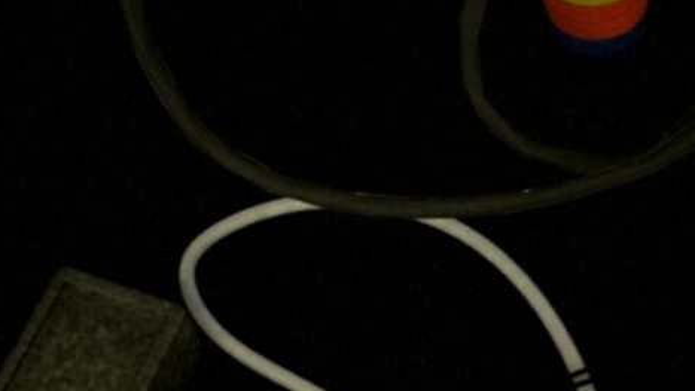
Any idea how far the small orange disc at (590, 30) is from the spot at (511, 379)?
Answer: I'd say 5.2 inches.
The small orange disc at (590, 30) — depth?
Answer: 23.0 inches from the camera.
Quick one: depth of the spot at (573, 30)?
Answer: Roughly 23.1 inches from the viewpoint.
